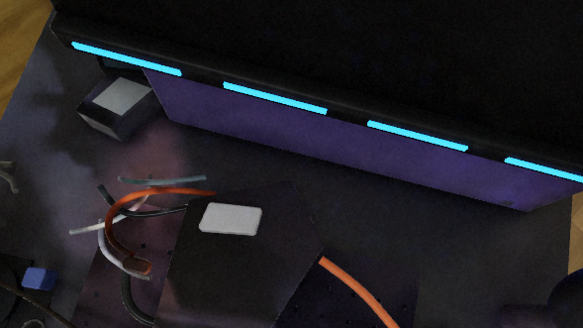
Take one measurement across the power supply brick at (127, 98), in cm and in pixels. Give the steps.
Real size ≈ 7.0 cm
Endpoints: (97, 129), (146, 80)
Apparent size = √((146 - 97)² + (129 - 80)²) = 69 px
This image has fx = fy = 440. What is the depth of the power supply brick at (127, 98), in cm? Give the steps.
Distance = focal length × real size / apparent size = 440 × 7.0 / 69 = 44.6 cm
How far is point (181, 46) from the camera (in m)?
0.33
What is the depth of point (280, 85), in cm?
32.7
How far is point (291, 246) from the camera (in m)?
0.39
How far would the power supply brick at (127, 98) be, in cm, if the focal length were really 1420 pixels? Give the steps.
Distance = focal length × real size / apparent size = 1420 × 7.0 / 69 = 144.1 cm
